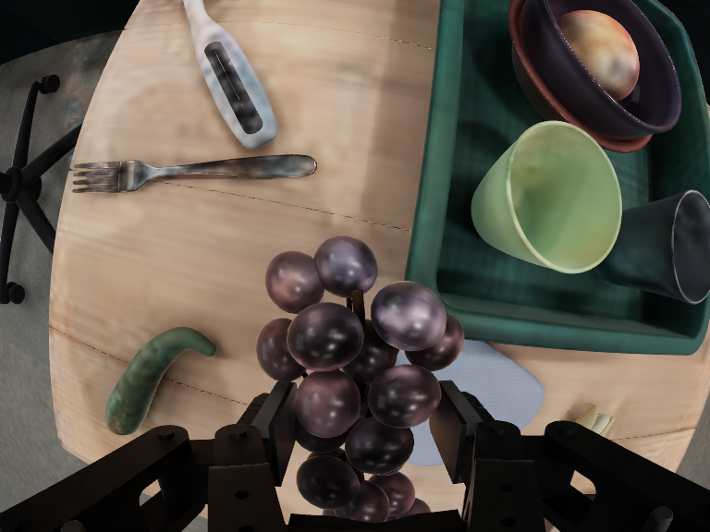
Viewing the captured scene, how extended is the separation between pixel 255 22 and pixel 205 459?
0.967ft

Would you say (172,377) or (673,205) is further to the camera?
(172,377)

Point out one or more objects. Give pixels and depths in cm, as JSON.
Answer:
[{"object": "dark purple grapes", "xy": [382, 402], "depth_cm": 8.8}, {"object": "light green cup", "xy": [573, 213], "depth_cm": 17.9}, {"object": "green vegetable", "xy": [121, 422], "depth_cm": 19.0}, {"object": "office chair", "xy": [21, 185], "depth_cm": 49.0}, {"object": "thin utensil", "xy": [280, 167], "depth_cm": 21.6}]

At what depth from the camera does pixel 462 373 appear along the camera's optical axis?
0.219 meters

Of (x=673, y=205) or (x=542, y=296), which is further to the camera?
(x=542, y=296)

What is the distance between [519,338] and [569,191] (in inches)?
4.16

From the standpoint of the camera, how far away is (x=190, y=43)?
8.40 inches

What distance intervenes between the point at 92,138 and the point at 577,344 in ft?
1.300

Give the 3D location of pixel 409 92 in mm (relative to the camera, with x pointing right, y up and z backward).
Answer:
(40, 129, -220)

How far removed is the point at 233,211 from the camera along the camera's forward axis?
0.220 meters

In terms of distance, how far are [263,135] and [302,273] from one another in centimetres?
14.8

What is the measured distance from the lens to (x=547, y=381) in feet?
0.756

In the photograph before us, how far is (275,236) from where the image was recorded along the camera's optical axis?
8.71 inches

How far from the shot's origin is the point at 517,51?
0.169 metres

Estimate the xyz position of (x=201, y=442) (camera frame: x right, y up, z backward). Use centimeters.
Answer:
(-4.1, -4.8, -7.3)

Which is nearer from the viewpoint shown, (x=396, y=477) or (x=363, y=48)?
(x=396, y=477)

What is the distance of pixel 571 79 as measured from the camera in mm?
147

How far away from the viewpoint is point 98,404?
0.222 m
